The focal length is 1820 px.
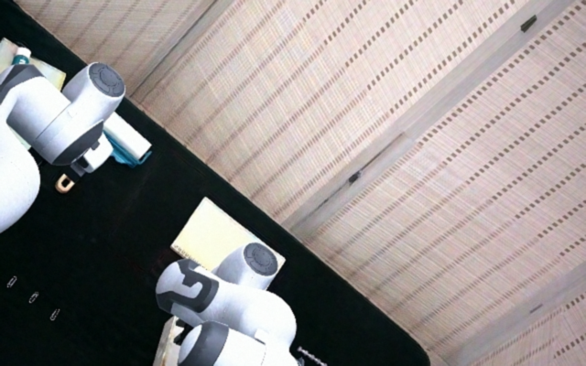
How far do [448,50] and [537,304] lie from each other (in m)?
0.701

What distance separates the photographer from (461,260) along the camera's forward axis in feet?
12.869

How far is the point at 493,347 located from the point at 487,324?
6.8 cm

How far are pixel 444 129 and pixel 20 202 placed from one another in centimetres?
121.5

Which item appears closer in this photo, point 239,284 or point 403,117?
point 239,284

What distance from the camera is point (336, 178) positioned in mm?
3873

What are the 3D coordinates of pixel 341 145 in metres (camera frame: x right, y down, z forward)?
(0.103, -0.080, 3.836)

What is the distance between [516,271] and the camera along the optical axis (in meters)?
3.890

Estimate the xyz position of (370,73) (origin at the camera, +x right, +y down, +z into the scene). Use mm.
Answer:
(158, -224, 3720)

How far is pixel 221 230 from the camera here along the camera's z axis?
12.123 feet

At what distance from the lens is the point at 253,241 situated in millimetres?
3722

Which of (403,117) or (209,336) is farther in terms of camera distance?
(403,117)

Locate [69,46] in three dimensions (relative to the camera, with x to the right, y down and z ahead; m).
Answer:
(-0.499, -0.305, 4.051)

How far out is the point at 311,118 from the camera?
3889 mm

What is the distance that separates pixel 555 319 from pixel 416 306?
332 millimetres

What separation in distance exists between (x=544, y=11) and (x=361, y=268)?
3.049ft

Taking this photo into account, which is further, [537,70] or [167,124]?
[167,124]

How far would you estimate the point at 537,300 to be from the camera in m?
3.939

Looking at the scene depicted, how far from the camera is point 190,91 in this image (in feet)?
13.739

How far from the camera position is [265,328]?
109.95 inches

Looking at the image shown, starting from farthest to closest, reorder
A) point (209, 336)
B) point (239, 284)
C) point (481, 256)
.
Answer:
point (481, 256) > point (239, 284) > point (209, 336)

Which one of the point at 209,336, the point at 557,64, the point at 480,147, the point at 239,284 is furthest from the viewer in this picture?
the point at 480,147

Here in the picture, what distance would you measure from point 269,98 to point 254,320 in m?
1.249
